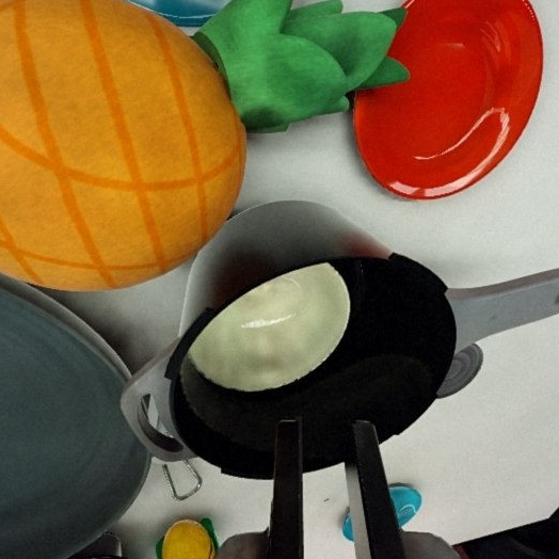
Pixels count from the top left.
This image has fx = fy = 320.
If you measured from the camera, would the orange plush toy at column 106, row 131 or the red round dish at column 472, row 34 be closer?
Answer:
The orange plush toy.
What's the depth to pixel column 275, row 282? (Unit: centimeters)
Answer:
Approximately 18.8 cm.
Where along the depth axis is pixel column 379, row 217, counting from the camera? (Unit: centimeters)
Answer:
Approximately 19.3 cm.
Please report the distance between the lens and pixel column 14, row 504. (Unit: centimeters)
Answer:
Approximately 22.9 cm.
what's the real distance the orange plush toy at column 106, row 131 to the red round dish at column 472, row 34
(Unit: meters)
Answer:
Approximately 0.174 m.
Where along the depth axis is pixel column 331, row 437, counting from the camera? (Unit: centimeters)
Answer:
Approximately 16.4 cm.
